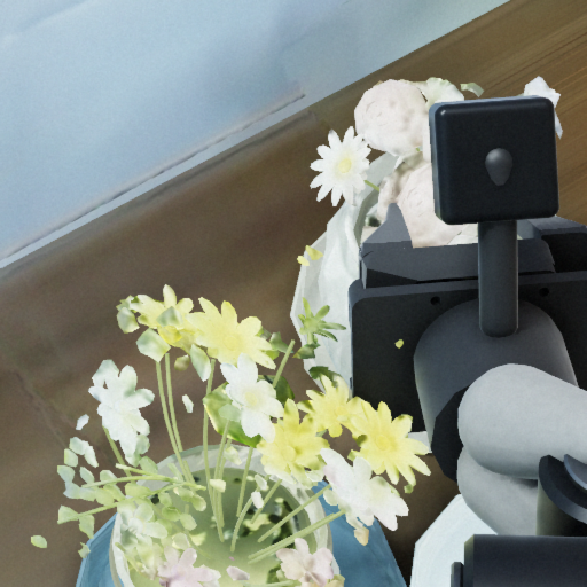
Question: How much distance separates the camera from the white pot at pixel (210, 537), in mm? Use a full sentence.
Answer: From the viewpoint of this photo, the white pot at pixel (210, 537) is 799 mm away.

Question: depth of the point at (399, 302)
Give it in mm. Use a full sentence.
Answer: The point at (399, 302) sits 756 mm from the camera.

Question: What's the camera depth reading for the point at (16, 541), in mm? Use a full sentence.
Answer: The point at (16, 541) lies at roughly 883 mm from the camera.

Question: How much further from the camera does the point at (430, 502) appear to be than the point at (394, 440), in mm? Use a full sentence.
Answer: Along the optical axis, the point at (430, 502) is offset behind the point at (394, 440) by 142 mm.

Question: From where this photo was taken, how far away is the point at (367, 521), in mm? Use a full sentence.
Answer: Measured from the camera, the point at (367, 521) is 725 mm away.

Question: The point at (52, 431) is how far from the camera, in mm? Use a full sentence.
Answer: The point at (52, 431) appears at a camera distance of 913 mm.

